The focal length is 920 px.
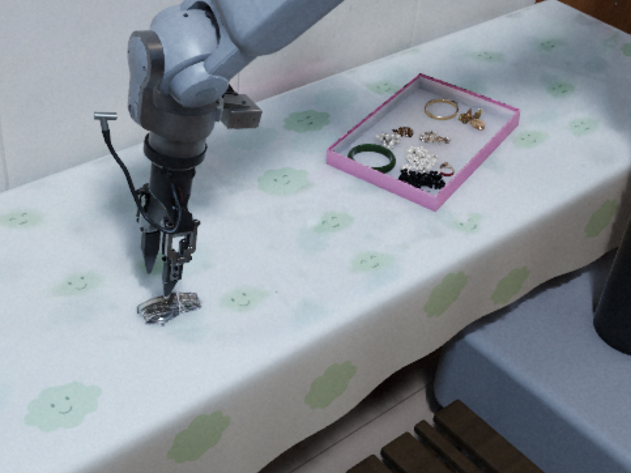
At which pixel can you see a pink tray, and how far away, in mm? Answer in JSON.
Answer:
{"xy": [460, 157], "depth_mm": 1476}

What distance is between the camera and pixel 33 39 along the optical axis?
1229 millimetres

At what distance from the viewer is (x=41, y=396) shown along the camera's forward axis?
3.403ft

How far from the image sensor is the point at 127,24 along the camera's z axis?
51.78 inches

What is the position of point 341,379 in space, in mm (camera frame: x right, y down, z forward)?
(34, 189, 1220)

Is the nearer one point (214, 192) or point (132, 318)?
point (132, 318)

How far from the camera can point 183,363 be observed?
1092 mm

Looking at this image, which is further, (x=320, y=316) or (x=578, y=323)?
(x=578, y=323)

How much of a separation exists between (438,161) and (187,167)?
579 millimetres

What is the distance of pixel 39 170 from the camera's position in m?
1.353

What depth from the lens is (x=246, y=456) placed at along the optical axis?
45.67 inches

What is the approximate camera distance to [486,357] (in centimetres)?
151.6

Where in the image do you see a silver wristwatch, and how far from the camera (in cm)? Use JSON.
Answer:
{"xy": [178, 301], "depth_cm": 115.1}

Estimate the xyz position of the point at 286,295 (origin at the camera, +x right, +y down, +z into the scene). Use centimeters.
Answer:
(-3.7, 7.7, 119.7)

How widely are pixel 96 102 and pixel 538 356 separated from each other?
805mm

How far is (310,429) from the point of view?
4.029 ft

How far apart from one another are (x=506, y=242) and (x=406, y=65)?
0.492 metres

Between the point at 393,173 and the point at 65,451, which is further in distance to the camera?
the point at 393,173

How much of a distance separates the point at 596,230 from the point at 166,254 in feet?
2.641
